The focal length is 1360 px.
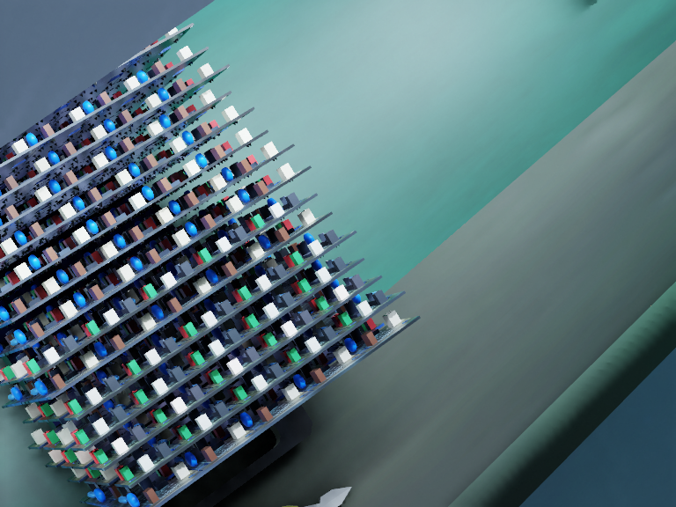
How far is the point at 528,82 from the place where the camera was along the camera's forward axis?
109.9 centimetres

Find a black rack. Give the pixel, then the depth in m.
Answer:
(297, 423), 0.938 m

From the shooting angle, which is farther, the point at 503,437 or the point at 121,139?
the point at 503,437

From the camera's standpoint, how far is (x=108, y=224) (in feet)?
2.580

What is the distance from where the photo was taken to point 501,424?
1.001 metres

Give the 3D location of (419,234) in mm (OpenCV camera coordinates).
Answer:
(62, -14, 1030)

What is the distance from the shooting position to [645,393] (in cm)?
104.1

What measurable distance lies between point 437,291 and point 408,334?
0.139 ft

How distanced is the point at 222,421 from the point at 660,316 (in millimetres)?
446

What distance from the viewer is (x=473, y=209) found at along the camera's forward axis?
1049mm

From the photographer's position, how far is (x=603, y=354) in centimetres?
104.2

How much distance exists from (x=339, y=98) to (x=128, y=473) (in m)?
0.401

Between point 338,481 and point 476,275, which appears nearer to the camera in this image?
point 338,481

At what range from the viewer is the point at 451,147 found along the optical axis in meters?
1.061

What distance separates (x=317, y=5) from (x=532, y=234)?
9.72 inches

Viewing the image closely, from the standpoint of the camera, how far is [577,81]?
1112 millimetres

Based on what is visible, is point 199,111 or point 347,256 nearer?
point 199,111

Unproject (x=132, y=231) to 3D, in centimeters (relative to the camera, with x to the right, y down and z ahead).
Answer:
(-11.9, -1.3, 78.7)
